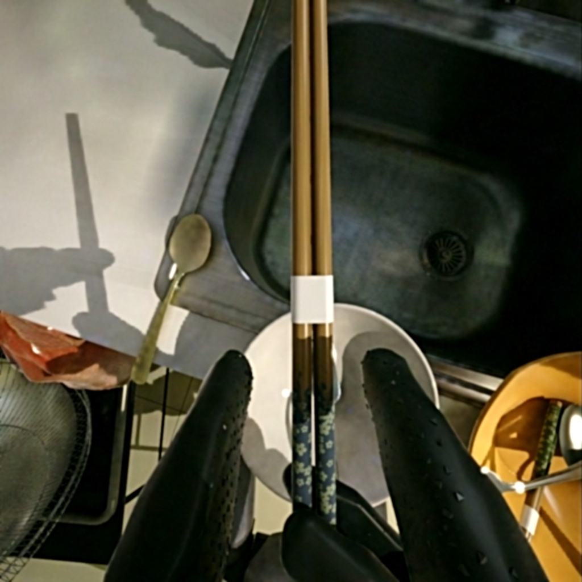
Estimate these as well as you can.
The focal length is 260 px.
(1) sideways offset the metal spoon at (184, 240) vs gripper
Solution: 12.3 centimeters left.
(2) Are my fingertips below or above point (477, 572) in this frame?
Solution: Above.
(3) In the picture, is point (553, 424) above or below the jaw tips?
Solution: Below.
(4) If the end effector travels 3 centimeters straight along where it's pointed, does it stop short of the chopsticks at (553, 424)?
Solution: Yes.
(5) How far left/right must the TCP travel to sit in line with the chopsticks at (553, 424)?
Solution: 23.9 centimeters right.
